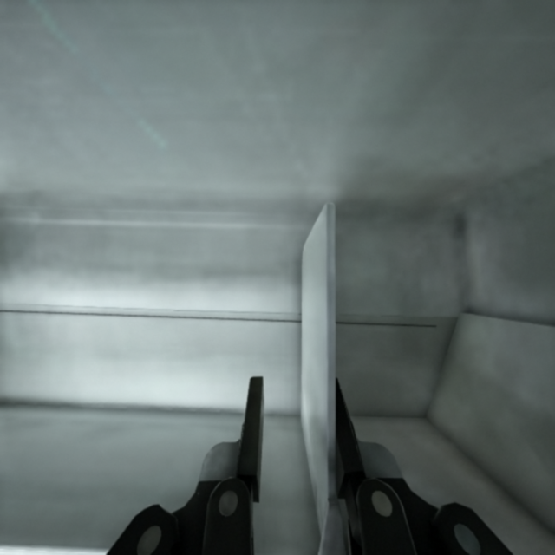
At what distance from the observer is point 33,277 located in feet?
0.555

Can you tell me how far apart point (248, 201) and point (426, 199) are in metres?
0.132

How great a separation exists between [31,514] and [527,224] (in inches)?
11.57

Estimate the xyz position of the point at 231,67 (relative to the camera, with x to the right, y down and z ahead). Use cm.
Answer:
(-1.4, -6.6, 6.4)

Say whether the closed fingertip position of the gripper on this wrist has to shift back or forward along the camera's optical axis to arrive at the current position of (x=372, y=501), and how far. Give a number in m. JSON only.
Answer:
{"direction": "back", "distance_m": 0.046}

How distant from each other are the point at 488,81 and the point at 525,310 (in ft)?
0.443

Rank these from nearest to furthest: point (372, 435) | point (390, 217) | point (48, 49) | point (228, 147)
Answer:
point (48, 49) → point (228, 147) → point (372, 435) → point (390, 217)

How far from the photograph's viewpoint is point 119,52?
0.061 m

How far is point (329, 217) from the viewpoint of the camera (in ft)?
0.245

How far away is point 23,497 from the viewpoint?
95 millimetres

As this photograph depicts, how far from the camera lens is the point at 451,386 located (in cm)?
15.2

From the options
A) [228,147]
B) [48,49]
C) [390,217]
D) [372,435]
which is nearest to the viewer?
[48,49]

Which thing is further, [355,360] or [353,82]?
[355,360]

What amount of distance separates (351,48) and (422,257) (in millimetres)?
155

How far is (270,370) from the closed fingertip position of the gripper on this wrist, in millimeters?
67

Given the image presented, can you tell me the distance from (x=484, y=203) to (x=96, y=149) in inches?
9.47

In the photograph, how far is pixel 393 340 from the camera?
166 mm

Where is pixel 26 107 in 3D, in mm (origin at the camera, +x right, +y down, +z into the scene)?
(-99, -67, 81)

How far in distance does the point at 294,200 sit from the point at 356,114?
0.256ft

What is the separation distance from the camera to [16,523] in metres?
0.085

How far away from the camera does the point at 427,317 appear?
0.546 feet

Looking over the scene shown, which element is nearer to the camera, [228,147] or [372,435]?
[228,147]

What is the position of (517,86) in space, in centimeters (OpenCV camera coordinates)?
(7.9, -6.3, 6.7)

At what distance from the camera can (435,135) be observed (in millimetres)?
89

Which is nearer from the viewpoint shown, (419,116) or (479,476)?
(419,116)

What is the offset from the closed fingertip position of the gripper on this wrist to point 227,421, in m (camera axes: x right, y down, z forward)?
(-0.045, 0.052, 0.051)

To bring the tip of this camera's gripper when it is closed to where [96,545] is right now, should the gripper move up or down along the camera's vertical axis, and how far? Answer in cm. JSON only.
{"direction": "down", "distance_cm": 4.8}
